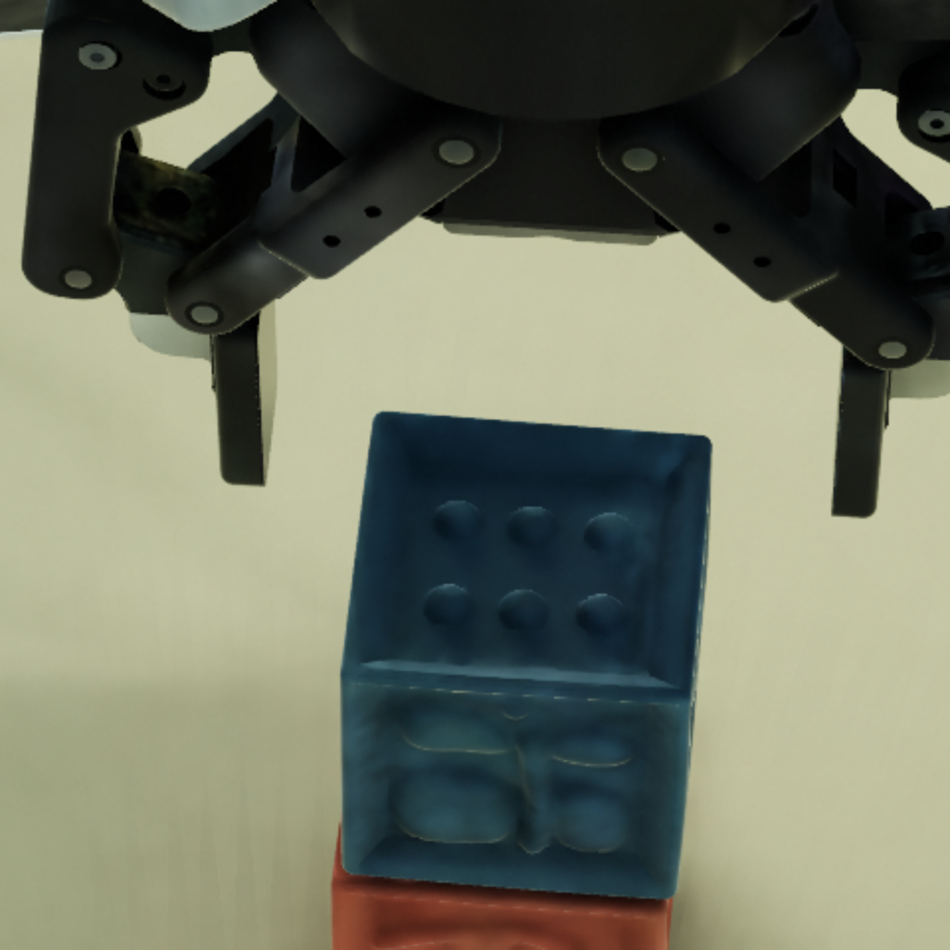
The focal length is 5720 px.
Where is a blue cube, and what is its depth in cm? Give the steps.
Location: (574, 561)
Opposite edges: (501, 886), (540, 423)
Span in the image = √((540 − 501)² + (886 − 423)²) = 465 px
True span ≈ 7.5 cm
Distance from the camera = focal length × true span / span in the image = 5720 × 7.5 / 465 = 92.3 cm
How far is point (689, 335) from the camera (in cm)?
107.6
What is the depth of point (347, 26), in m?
0.766
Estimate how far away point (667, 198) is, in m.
0.804
